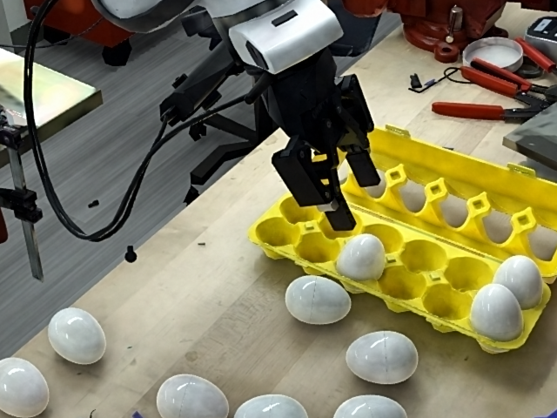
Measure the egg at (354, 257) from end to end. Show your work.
True size ~ 4.6 cm
Edges: (337, 257), (385, 257)
Size in the image = 385 - 337 = 48 px
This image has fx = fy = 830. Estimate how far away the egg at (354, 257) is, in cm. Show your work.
Depth = focal length * true size / size in the image = 830 * 4.6 / 48 = 79.5 cm
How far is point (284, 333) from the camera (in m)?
0.80
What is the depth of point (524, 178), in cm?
85.7
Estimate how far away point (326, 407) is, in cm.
72.6
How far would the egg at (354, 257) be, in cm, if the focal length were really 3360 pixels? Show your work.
Depth = focal length * true size / size in the image = 3360 * 4.6 / 48 = 322.0 cm
